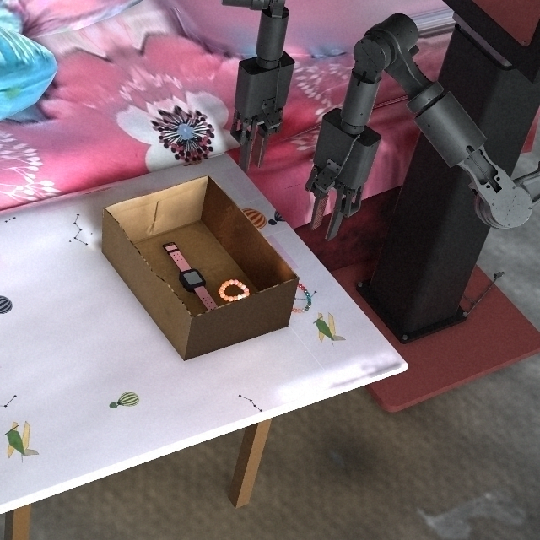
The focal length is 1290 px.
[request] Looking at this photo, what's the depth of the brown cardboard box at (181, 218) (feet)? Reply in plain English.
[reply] The camera is 8.0 ft from the brown cardboard box at (181, 218).
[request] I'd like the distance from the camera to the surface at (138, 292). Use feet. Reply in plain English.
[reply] Depth: 7.5 ft.
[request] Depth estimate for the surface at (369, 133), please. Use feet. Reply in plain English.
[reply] Around 6.7 ft.
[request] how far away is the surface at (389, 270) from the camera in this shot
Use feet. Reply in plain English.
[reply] About 9.5 ft from the camera.
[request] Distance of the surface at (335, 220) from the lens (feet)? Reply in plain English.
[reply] 7.1 ft or so.
